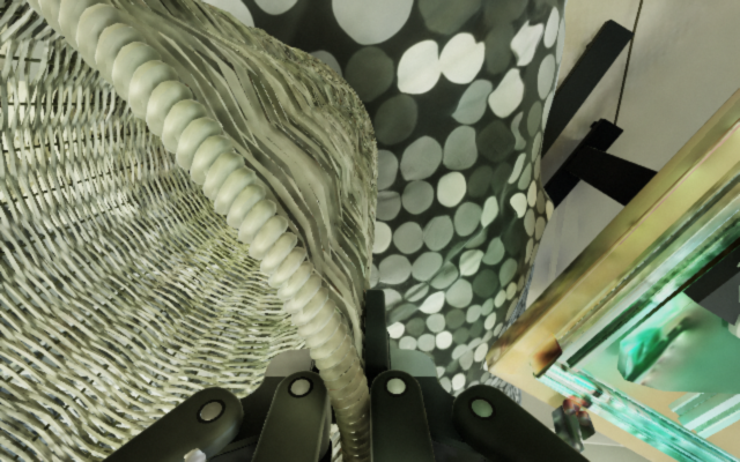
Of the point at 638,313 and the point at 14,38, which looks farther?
the point at 638,313

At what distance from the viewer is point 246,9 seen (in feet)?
1.130

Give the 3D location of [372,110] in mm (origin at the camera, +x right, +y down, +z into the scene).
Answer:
(3, -130, 354)

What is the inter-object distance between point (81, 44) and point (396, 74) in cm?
32.9

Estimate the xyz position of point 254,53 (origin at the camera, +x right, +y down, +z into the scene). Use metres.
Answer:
(-0.040, -0.061, 0.113)

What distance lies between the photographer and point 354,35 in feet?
1.081

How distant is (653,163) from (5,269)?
1406mm

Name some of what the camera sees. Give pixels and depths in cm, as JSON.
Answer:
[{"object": "wicker basket", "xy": [305, 186], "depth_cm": 7.7}]

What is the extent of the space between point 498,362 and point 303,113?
51.6 centimetres

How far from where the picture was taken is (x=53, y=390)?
206mm

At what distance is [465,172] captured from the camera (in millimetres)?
403

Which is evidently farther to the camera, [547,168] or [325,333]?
[547,168]

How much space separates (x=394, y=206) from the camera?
0.401 m

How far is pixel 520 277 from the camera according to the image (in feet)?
1.742

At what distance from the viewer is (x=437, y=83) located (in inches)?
13.75

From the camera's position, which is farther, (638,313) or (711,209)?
(638,313)

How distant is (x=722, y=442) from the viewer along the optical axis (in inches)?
19.41

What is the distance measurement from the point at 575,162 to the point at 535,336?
0.695 metres
